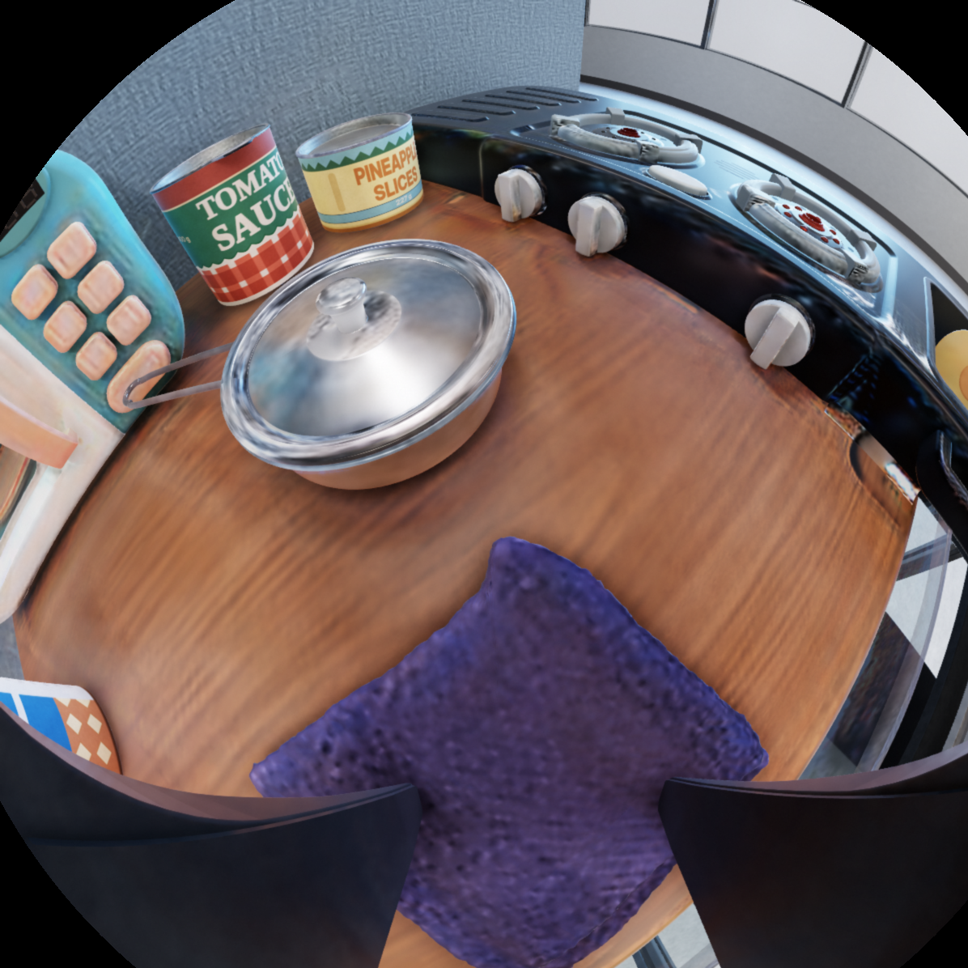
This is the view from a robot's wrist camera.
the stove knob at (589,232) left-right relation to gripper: Right
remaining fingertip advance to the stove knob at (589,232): 102 millimeters
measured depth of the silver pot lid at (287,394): 102 millimeters
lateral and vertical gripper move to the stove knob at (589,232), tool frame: 26 millimeters right and 177 millimeters up
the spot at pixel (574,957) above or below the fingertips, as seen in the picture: Below
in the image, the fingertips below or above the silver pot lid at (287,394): Below
